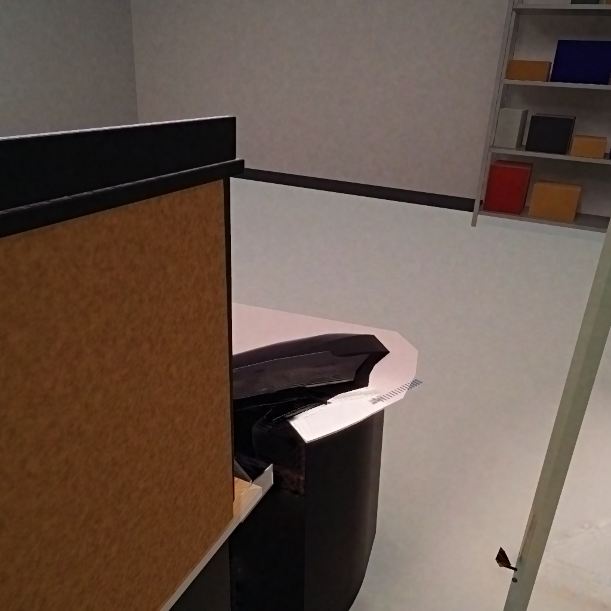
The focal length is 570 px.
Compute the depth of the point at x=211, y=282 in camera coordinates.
The estimated depth of the point at x=211, y=282 from the camera is 45.6 centimetres.

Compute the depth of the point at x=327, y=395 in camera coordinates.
The estimated depth of the point at x=327, y=395 from the camera is 89.0 centimetres.

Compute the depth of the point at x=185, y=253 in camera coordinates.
The estimated depth of the point at x=185, y=253 from the camera is 41.5 centimetres.

